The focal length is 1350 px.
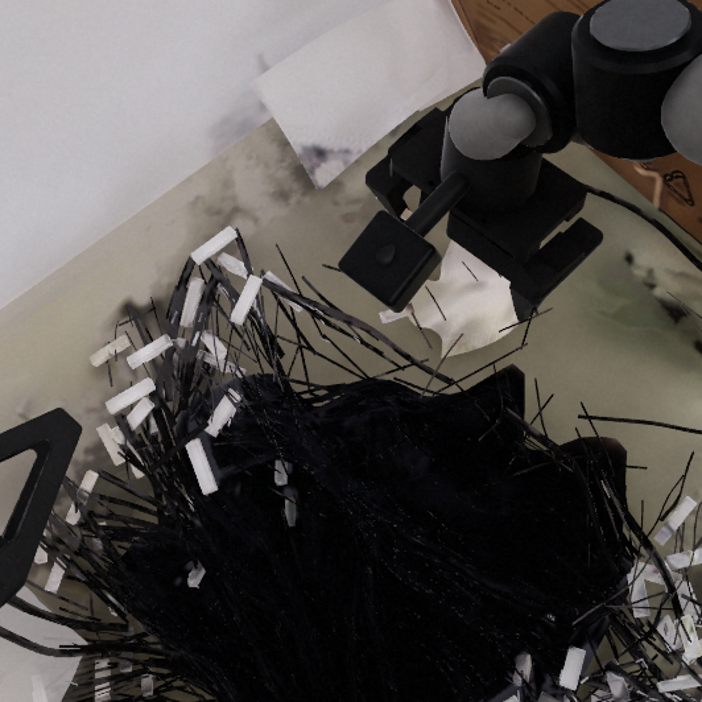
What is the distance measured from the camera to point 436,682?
70.6 centimetres

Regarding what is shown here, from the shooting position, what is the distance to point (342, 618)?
28.98 inches

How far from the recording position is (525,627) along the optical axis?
686 mm

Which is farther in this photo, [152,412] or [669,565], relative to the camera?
[152,412]

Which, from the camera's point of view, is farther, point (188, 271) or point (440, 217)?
point (188, 271)

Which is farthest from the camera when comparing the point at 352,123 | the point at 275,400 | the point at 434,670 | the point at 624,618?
the point at 352,123

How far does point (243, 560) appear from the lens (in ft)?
2.492

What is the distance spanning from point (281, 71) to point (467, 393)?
273 millimetres

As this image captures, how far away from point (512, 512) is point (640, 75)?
23.7 centimetres

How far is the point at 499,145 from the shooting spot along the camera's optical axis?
70.0 cm

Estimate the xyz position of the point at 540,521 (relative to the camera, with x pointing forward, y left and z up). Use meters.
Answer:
(0.711, -0.100, -0.090)

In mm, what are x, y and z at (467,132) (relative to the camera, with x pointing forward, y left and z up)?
(715, -62, 116)

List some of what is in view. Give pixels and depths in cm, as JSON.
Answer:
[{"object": "white paper sheet", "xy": [338, 116], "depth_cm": 93.0}]

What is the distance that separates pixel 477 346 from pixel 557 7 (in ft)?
0.717

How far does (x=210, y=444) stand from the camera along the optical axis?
2.526ft

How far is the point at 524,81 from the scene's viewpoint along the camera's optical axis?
0.669 meters

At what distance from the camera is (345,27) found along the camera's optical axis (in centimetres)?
90.7

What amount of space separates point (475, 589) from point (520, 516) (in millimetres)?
47
